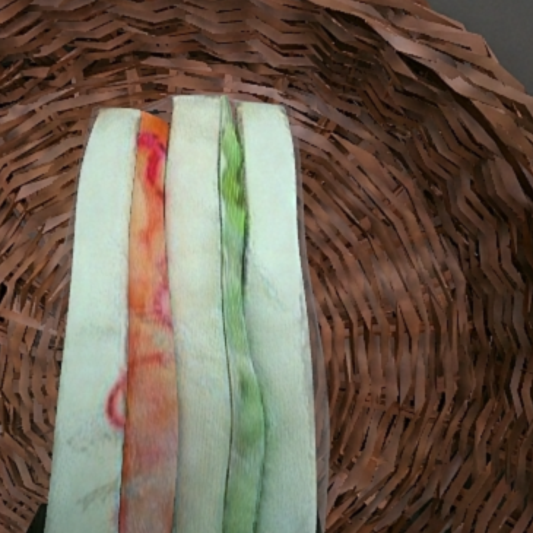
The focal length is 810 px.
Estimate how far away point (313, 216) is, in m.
0.285
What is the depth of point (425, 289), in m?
0.288
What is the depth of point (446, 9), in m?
0.281
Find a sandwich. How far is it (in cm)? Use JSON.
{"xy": [183, 405], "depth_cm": 14.8}
